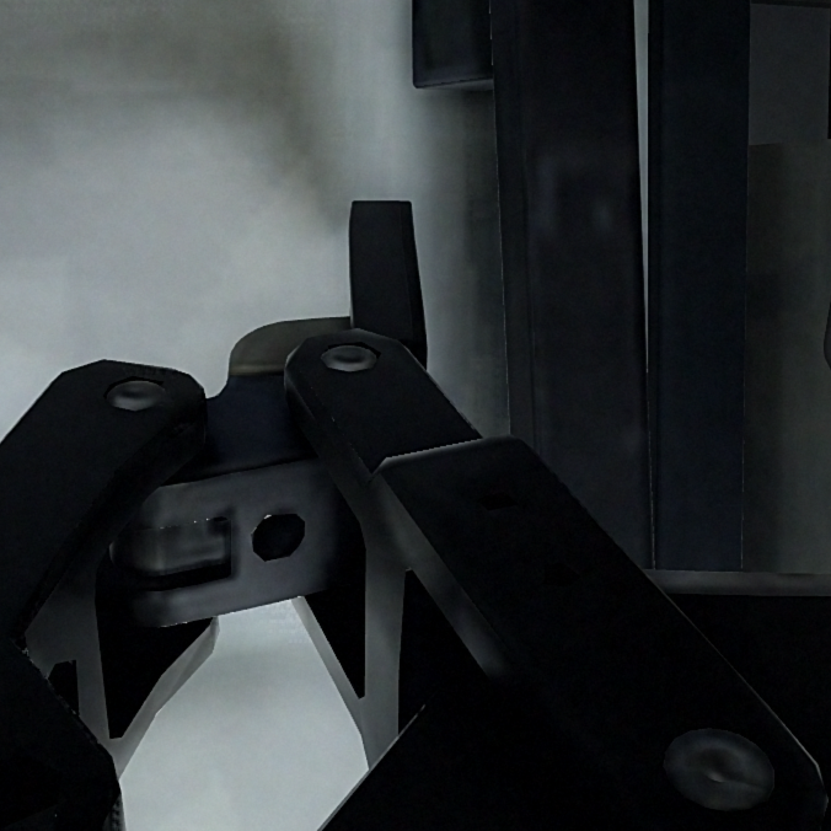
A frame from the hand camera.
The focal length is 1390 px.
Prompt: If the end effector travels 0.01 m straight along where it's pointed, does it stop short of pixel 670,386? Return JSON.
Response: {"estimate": true}

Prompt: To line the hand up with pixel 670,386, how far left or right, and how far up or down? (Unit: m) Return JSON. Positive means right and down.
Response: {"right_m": 0.014, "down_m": 0.031}

